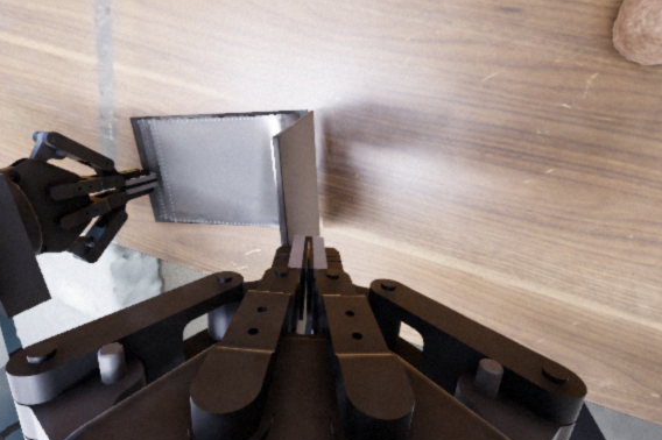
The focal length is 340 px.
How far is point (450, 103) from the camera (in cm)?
28.9
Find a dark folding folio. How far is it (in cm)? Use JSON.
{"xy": [213, 189], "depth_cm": 35.6}
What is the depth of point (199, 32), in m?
0.316
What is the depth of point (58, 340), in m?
0.076
